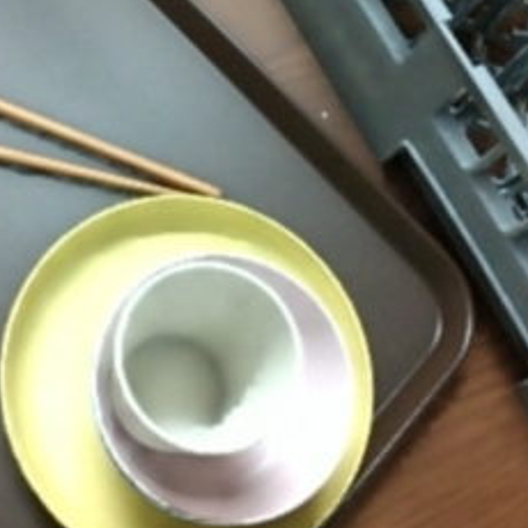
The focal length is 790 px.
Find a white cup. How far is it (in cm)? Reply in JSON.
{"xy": [228, 345], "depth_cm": 37.0}
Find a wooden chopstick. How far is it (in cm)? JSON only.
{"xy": [164, 173], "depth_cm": 43.4}
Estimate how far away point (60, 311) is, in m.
0.398
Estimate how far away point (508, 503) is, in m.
0.426
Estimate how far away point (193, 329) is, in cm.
37.8
